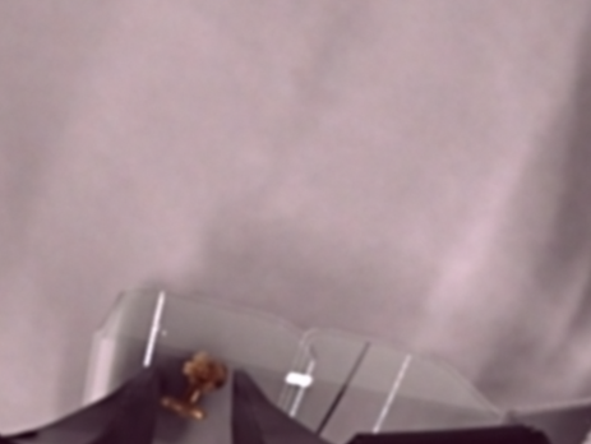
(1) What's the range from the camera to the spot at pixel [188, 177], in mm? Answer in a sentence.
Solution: That's 143mm.
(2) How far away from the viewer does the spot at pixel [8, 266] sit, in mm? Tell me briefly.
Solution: Depth: 135mm.
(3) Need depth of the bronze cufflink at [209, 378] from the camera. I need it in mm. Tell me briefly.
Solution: Maybe 138mm.
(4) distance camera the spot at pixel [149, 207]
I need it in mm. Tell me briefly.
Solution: Roughly 142mm from the viewpoint.
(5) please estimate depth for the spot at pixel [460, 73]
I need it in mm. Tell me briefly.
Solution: 154mm.
